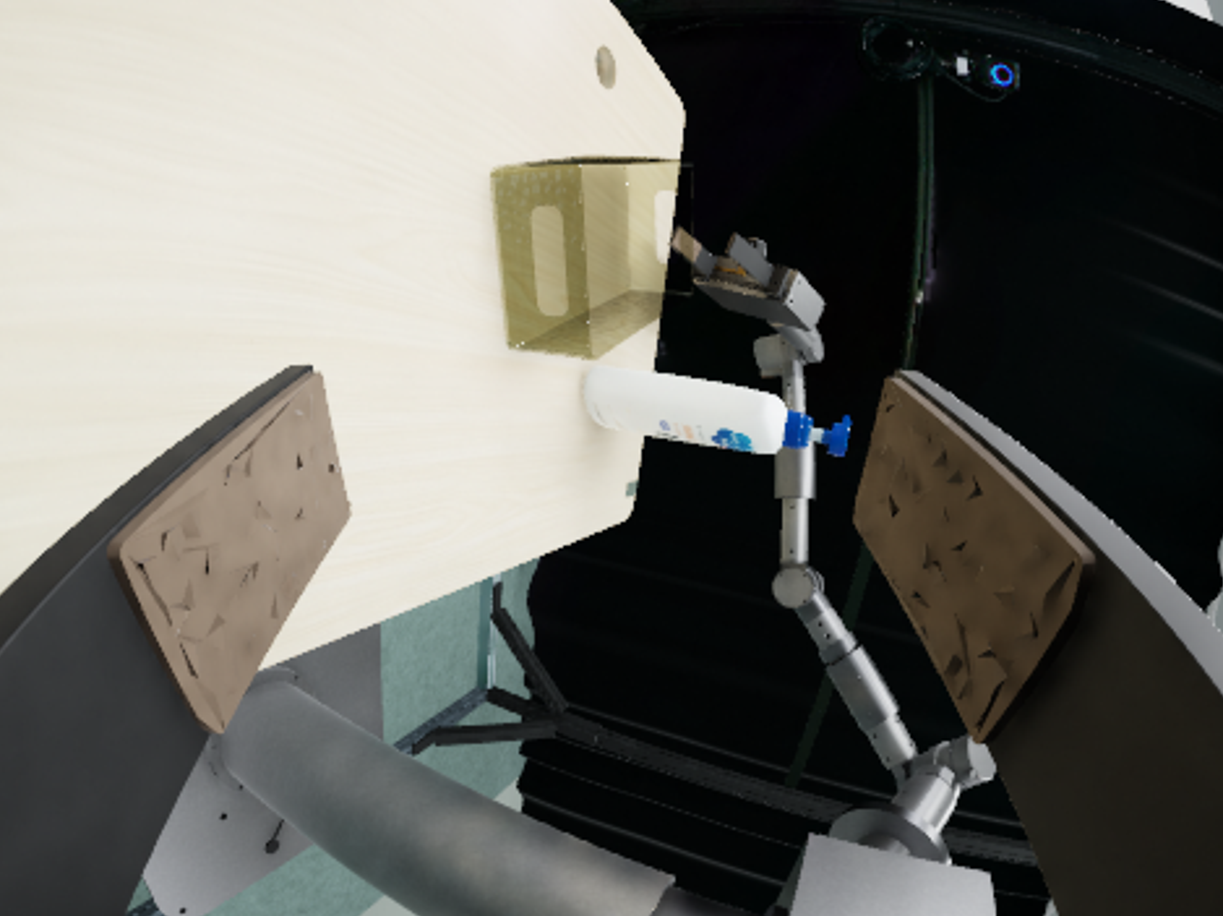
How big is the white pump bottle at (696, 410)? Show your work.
Actual span ≈ 20.2 cm
Endpoints: (584, 393), (784, 425)
Span in the image = √((784 − 584)² + (425 − 393)²) = 203 px
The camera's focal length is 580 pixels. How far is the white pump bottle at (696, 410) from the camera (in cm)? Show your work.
Distance from the camera = focal length × actual span / span in the image = 580 × 20.2 / 203 = 57.7 cm
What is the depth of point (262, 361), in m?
0.258
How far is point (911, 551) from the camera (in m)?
0.066
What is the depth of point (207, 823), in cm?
58.6
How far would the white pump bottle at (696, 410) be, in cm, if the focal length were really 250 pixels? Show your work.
Distance from the camera = focal length × actual span / span in the image = 250 × 20.2 / 203 = 24.9 cm
